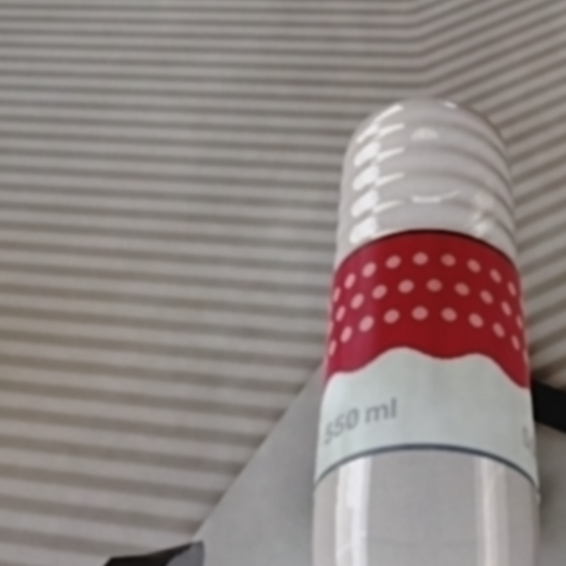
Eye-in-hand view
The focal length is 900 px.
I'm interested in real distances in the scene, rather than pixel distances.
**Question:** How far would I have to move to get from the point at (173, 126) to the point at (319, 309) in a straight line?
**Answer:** 13.6 centimeters

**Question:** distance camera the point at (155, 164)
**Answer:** 41.9 centimeters

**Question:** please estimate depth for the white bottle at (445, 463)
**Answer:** 22.5 centimeters

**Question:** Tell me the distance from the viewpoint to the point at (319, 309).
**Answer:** 34.8 centimeters

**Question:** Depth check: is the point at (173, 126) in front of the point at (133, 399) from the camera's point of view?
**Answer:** No

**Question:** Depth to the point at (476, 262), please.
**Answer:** 27.0 centimeters

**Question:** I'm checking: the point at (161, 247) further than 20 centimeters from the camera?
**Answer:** Yes

